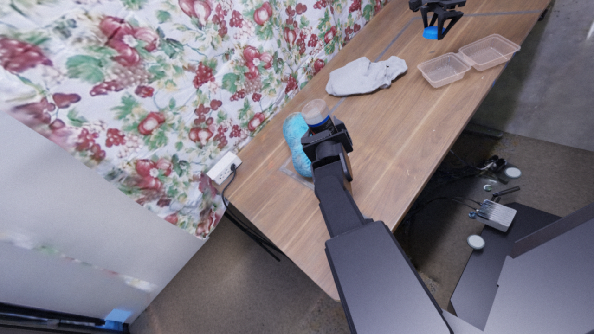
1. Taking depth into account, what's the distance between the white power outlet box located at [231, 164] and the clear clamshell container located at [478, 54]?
1035 millimetres
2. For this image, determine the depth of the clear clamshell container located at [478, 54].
902 millimetres
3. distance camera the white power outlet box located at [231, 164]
1025 millimetres
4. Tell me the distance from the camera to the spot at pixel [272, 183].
916 millimetres
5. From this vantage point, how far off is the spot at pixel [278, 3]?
1011 millimetres
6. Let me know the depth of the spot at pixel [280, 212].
817 millimetres
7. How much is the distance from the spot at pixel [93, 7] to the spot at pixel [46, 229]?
1255 millimetres
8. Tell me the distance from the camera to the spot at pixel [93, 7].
659 millimetres
